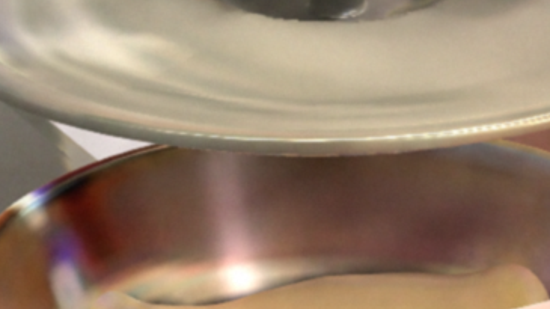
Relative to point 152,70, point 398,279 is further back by 12.0cm.
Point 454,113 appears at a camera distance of 46.4cm.
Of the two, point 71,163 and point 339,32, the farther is point 71,163.
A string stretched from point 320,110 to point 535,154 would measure 13.7cm.
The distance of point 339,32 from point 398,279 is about 12.3cm.
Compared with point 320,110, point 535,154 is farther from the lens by 12.9cm.
